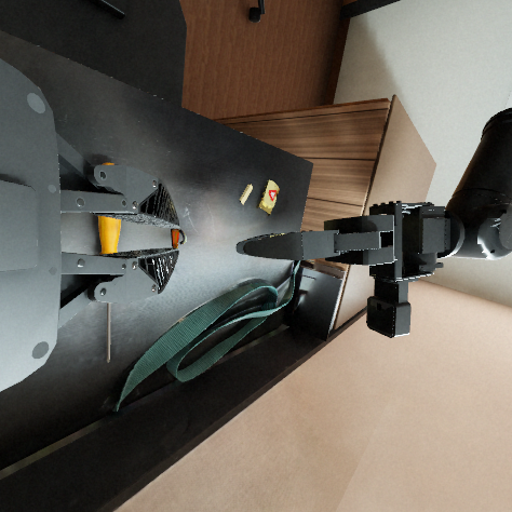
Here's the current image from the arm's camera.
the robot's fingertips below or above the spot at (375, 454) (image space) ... above
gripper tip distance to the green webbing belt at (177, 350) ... 220 millimeters
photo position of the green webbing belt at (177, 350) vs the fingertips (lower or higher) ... lower
